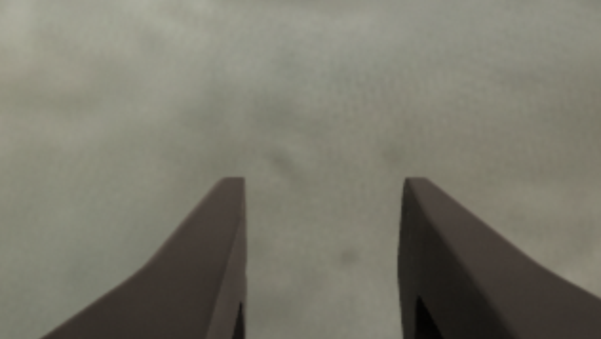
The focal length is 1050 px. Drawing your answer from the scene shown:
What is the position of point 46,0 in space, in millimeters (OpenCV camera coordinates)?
(-52, -34, 210)

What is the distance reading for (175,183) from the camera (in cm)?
21.0

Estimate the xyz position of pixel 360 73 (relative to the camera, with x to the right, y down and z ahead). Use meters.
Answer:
(0.012, -0.020, 0.216)

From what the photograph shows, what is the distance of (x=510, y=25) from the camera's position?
0.726 feet

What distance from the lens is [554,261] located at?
0.217 metres

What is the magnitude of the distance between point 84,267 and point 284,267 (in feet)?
0.129

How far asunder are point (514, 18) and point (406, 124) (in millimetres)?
33

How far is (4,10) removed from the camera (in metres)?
0.209

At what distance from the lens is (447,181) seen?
0.710ft

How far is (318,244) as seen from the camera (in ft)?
0.695

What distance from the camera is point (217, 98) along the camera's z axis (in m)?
0.212

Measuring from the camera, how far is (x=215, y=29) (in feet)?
0.701

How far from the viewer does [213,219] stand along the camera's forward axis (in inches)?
4.09

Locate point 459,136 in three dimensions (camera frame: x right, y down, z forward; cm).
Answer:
(3.3, -0.7, 21.8)

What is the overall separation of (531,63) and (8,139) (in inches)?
4.29
